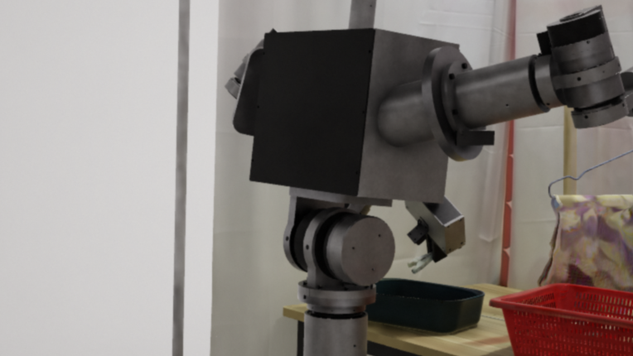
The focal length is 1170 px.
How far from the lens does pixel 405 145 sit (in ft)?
5.620

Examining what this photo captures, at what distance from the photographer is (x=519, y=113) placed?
1.605m

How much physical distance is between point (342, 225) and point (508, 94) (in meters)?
0.344

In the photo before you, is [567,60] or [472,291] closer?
[567,60]

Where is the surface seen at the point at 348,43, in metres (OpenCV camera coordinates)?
(0.047, -0.199, 1.726)

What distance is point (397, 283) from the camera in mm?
2382

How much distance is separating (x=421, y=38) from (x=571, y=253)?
0.680m

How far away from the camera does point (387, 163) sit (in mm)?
1712

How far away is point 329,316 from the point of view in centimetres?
182.0

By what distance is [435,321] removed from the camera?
215.6cm

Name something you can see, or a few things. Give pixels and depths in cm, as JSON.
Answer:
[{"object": "dark teal box", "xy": [447, 313], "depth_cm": 215.0}]

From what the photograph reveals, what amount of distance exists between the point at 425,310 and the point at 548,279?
0.865 ft

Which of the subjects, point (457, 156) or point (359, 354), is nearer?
point (457, 156)

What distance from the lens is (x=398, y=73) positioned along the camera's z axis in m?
1.712

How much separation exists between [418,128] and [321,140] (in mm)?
166

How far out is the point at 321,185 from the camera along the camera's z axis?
1754mm

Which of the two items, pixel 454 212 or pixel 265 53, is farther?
pixel 454 212

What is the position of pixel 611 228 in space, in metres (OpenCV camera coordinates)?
(0.564, 0.098, 2.240)
